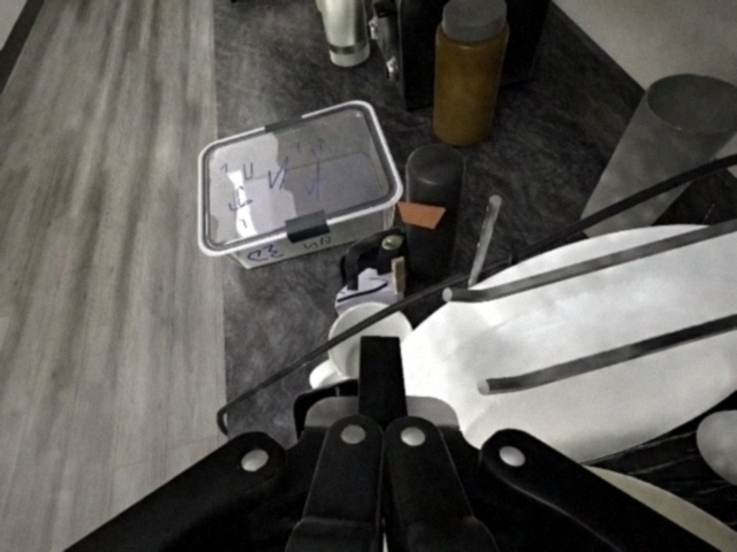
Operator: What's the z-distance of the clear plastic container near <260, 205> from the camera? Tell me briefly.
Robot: The depth of the clear plastic container near <260, 205> is 0.498 metres.
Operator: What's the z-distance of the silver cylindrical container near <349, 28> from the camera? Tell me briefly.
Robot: The depth of the silver cylindrical container near <349, 28> is 0.697 metres.
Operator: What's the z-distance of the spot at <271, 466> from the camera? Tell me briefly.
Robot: The depth of the spot at <271, 466> is 0.068 metres.
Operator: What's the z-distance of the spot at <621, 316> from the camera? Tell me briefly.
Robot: The depth of the spot at <621, 316> is 0.154 metres.
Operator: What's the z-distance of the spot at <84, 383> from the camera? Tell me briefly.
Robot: The depth of the spot at <84, 383> is 1.438 metres.
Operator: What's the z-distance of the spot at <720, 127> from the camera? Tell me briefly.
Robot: The depth of the spot at <720, 127> is 0.368 metres.
